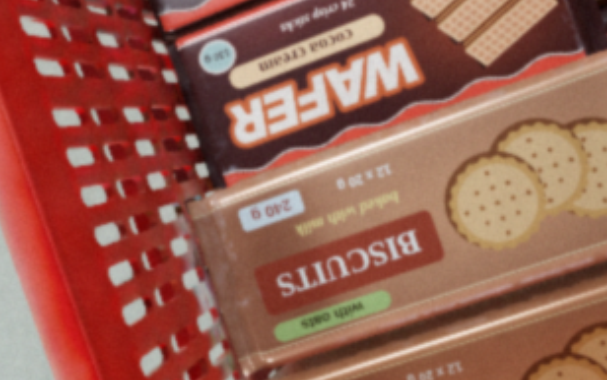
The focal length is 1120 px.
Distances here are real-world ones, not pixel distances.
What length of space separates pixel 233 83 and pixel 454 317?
163mm

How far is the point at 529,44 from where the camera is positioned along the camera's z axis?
557 millimetres

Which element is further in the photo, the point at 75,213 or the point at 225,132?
the point at 225,132

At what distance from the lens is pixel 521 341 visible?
0.49 metres

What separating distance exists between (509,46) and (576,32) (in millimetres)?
32

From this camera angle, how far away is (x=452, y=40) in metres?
0.56

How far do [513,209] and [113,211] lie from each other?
0.17m

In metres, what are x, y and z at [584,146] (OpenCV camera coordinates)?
(0.118, -0.018, 0.484)

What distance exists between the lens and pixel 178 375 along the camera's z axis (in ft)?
1.45

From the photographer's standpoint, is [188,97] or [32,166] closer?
[32,166]

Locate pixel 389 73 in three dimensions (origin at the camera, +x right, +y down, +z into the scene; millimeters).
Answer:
(42, -58, 563)

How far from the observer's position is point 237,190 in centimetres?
50.6

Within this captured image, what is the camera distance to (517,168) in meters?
0.49

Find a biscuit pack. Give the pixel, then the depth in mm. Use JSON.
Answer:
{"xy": [353, 215], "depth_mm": 498}

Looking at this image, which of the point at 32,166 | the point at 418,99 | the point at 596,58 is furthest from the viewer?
the point at 418,99

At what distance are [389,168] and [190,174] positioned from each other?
0.11m

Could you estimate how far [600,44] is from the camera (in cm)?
56.1

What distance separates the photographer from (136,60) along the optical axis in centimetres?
53.0
